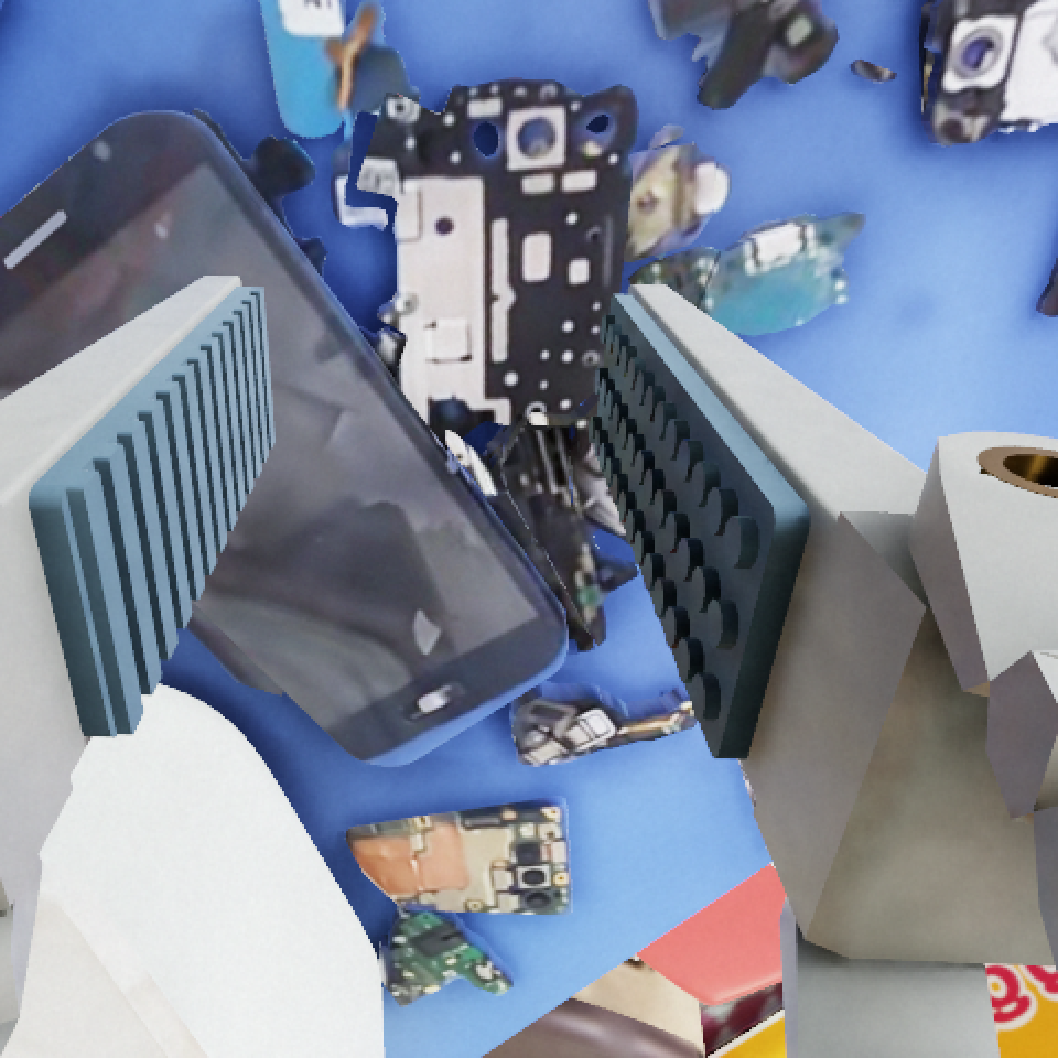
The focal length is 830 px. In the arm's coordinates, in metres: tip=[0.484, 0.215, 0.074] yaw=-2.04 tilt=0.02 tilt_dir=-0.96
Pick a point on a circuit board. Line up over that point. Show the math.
Circuit board: at (433, 871)
Going straight down, the gripper lands at: (435, 271)
Gap right in the picture ≈ 0.003 m
Gap up in the picture ≈ -0.162 m
Picture right, in the arm's axes = (cos(yaw), sin(yaw)) = (cos(-2.04), sin(-2.04)) = (-0.452, -0.892)
Picture up, in the arm's axes = (-sin(yaw), cos(yaw)) = (0.892, -0.452)
Move = gap right × picture right + gap up × picture up = 0.003 × (-0.452, -0.892) + (-0.162) × (0.892, -0.452) = (-0.146, 0.071) m
Goal = tip + move = (0.484, 0.215) + (-0.146, 0.071) = (0.338, 0.286) m
Length of the move = √((-0.146)² + 0.071²) = 0.162 m
Lined up already (within 0.02 m)? 0.162 ≥ 0.02, so no
